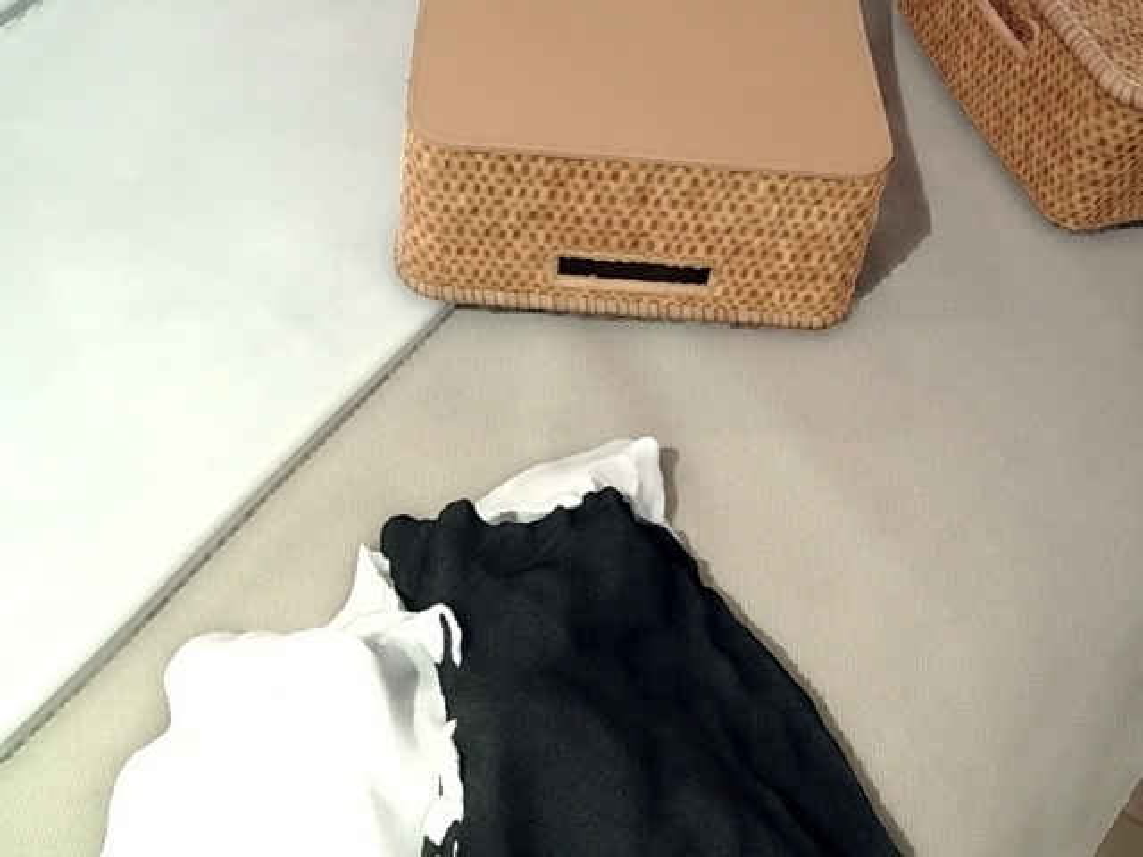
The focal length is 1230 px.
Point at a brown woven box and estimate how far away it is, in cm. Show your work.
Position in the image: (559, 149)
Endpoints: (404, 132), (889, 169)
Apparent span = sqrt((889 - 404)^2 + (169 - 132)^2) = 486 px
Physical span ≈ 26.8 cm
Distance = focal length * physical span / apparent span = 1230 * 26.8 / 486 = 67.8 cm
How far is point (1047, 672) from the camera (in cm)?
69.2
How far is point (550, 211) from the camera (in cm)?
70.6
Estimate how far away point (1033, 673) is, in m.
0.687
